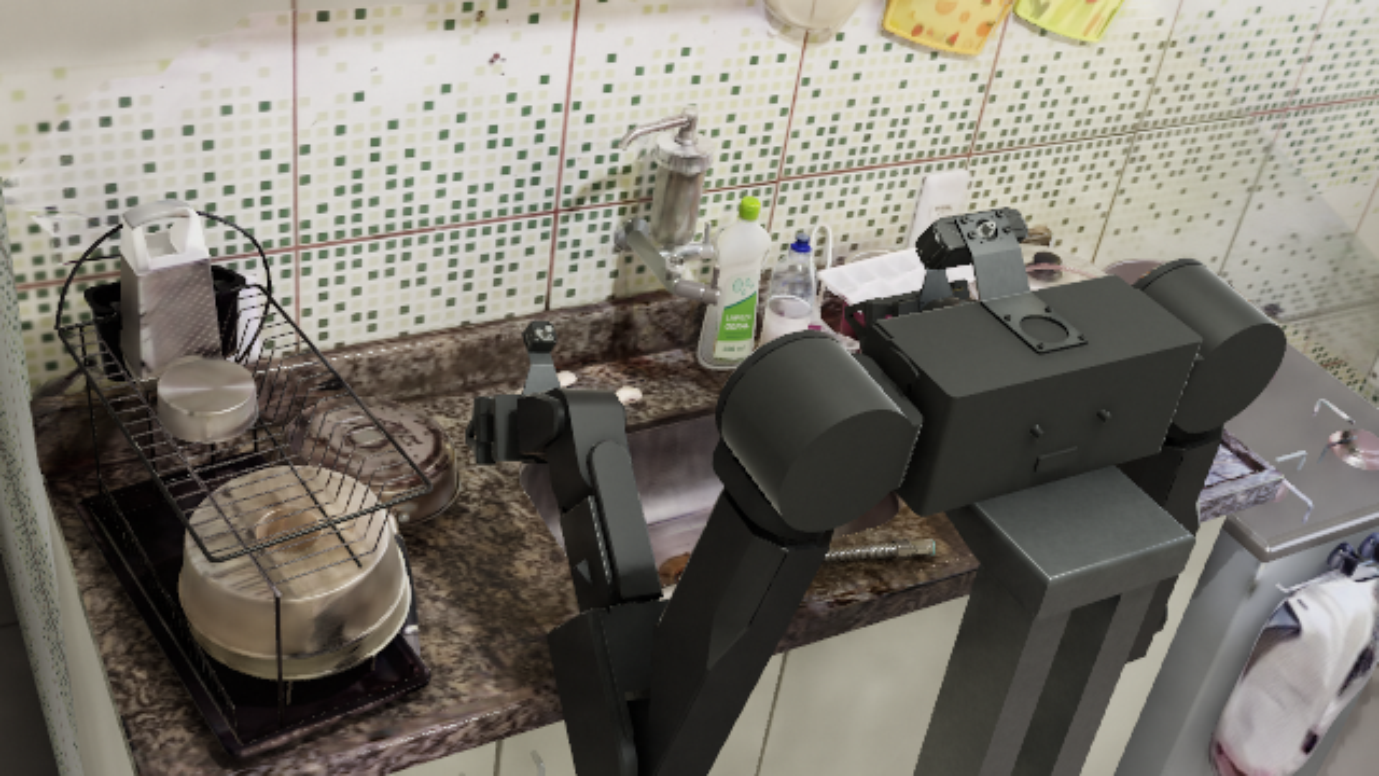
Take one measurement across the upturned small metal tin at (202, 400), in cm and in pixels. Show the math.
Actual size: about 8.9 cm
Endpoints: (157, 400), (256, 400)
Size in the image = 256 - 157 = 99 px
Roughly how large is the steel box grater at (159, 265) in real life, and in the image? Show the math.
Actual size: about 16.3 cm
Endpoints: (152, 203), (172, 366)
Size in the image = sqrt((172 - 152)^2 + (366 - 203)^2) = 164 px
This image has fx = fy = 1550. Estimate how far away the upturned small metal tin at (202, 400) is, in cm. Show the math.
Distance from the camera = focal length * actual size / size in the image = 1550 * 8.9 / 99 = 139.3 cm
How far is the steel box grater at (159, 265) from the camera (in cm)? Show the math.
Distance from the camera = focal length * actual size / size in the image = 1550 * 16.3 / 164 = 154.1 cm
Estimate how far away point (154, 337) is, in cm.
147.2
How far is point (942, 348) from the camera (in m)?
1.200
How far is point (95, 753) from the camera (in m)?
1.746
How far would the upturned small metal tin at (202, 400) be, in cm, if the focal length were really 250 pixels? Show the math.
Distance from the camera = focal length * actual size / size in the image = 250 * 8.9 / 99 = 22.5 cm
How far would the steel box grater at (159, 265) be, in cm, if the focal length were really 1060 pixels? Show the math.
Distance from the camera = focal length * actual size / size in the image = 1060 * 16.3 / 164 = 105.4 cm
